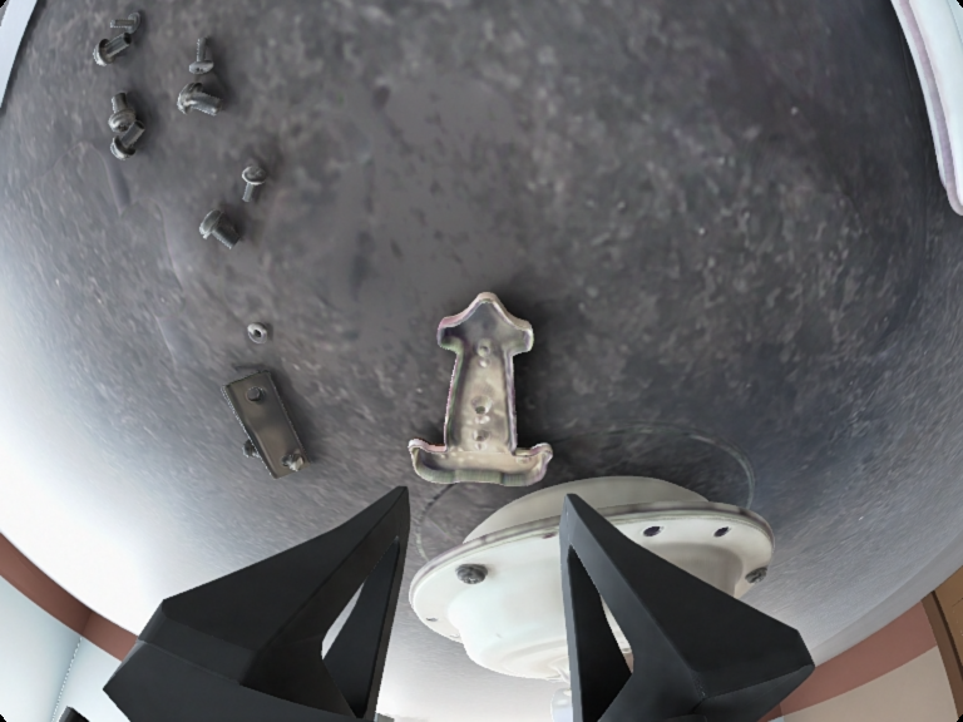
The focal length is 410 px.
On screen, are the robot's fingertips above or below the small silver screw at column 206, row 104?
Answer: below
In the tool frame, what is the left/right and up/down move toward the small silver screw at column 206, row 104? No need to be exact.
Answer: 9 cm to the left, then 12 cm up
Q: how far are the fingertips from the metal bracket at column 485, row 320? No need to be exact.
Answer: 6 cm
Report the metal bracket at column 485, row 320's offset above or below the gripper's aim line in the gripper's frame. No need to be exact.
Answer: 4 cm up
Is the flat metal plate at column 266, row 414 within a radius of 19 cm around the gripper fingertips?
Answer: yes
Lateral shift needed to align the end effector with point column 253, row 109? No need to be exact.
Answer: 7 cm to the left
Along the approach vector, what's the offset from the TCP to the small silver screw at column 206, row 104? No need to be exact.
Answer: 2 cm
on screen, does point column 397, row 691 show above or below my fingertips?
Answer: below
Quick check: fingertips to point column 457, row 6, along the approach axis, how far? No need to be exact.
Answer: 2 cm
